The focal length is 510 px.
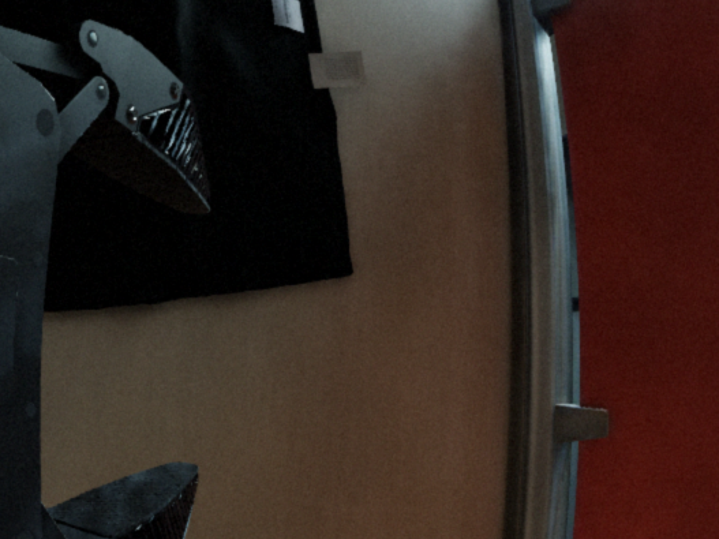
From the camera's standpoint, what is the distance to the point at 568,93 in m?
0.711

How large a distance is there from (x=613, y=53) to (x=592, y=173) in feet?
0.679

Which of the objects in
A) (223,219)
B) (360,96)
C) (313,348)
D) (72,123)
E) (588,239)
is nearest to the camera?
(72,123)

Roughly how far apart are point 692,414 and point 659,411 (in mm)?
42

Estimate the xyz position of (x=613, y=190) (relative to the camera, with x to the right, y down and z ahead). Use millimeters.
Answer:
(346, -109, 632)

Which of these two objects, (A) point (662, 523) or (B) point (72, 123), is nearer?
(B) point (72, 123)

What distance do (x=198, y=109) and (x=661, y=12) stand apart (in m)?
0.703

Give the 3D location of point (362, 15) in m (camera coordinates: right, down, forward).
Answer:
(0.000, -0.265, 0.489)

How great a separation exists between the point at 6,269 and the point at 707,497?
656 millimetres

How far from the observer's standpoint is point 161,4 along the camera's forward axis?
30.5 centimetres

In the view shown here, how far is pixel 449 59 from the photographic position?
0.616 m

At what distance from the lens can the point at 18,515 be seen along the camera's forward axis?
2.39 inches

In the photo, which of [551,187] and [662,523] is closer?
[662,523]

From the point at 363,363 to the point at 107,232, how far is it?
23.8 cm

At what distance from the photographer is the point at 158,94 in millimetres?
128

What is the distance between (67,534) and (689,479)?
0.620m

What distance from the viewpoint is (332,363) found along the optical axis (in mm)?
400

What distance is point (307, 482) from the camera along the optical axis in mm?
363

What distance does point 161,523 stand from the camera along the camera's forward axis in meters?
0.129

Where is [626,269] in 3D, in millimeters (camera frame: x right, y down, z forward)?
(345, 0, 596)

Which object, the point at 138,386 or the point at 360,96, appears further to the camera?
the point at 360,96

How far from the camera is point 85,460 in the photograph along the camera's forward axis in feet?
0.808

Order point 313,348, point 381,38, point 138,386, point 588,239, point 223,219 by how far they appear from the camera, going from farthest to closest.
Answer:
1. point 588,239
2. point 381,38
3. point 313,348
4. point 223,219
5. point 138,386
